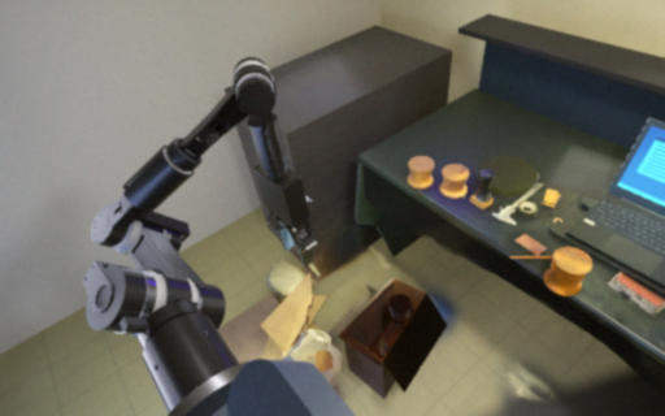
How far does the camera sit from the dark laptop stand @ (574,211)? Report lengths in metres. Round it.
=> 1.2 m
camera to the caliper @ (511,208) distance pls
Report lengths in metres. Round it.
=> 1.3 m
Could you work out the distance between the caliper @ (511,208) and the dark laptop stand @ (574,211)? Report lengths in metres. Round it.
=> 0.2 m
